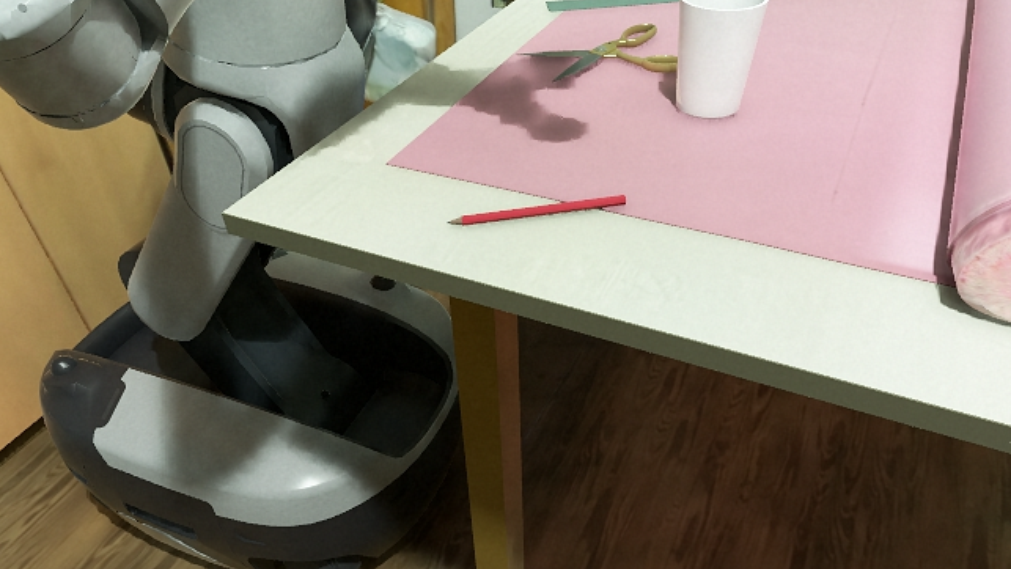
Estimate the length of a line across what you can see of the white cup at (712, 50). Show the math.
Physical size ≈ 7.3 cm
Edge pixels: (677, 49), (754, 52)
Apparent size = sqrt((754 - 677)^2 + (52 - 49)^2) = 77 px
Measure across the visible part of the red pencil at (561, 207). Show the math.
Physical size ≈ 15.7 cm
Edge pixels: (446, 223), (625, 199)
Apparent size = sqrt((625 - 446)^2 + (223 - 199)^2) = 181 px
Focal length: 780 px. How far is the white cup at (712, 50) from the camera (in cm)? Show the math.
Distance = focal length * physical size / apparent size = 780 * 7.3 / 77 = 73.9 cm
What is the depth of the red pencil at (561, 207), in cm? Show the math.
Distance = focal length * physical size / apparent size = 780 * 15.7 / 181 = 67.7 cm
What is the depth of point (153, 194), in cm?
184.6
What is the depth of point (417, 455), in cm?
133.1
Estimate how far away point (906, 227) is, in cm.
63.9
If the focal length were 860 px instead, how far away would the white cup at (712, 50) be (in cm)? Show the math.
Distance = focal length * physical size / apparent size = 860 * 7.3 / 77 = 81.5 cm
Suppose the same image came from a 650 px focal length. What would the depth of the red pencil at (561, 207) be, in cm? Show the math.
Distance = focal length * physical size / apparent size = 650 * 15.7 / 181 = 56.4 cm
